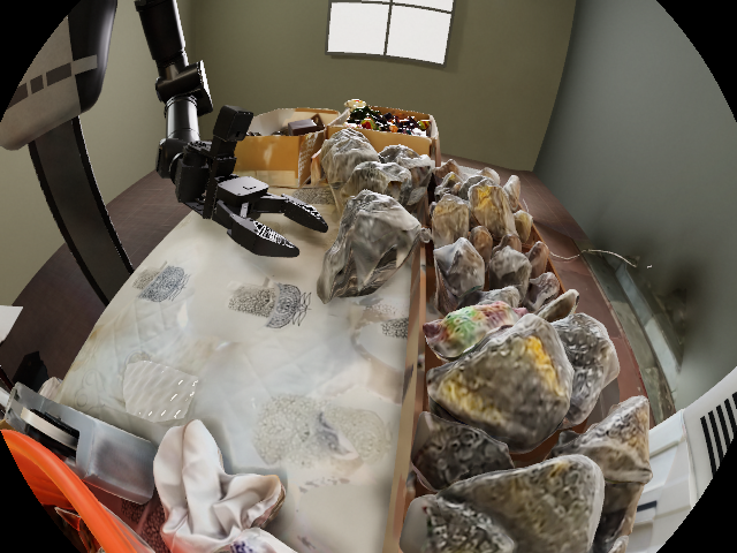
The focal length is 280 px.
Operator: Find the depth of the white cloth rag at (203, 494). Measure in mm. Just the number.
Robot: 146
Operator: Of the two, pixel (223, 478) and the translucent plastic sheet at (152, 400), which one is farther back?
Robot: translucent plastic sheet at (152, 400)
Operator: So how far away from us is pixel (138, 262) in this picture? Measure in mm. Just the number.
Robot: 1390
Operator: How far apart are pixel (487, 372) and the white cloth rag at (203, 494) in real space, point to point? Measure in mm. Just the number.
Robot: 246
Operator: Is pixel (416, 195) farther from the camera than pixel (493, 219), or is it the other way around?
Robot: pixel (416, 195)
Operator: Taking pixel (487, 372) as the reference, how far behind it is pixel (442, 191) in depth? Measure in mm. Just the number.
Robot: 297
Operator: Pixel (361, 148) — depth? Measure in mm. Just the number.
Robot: 434
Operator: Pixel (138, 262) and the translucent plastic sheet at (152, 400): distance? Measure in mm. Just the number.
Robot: 1755
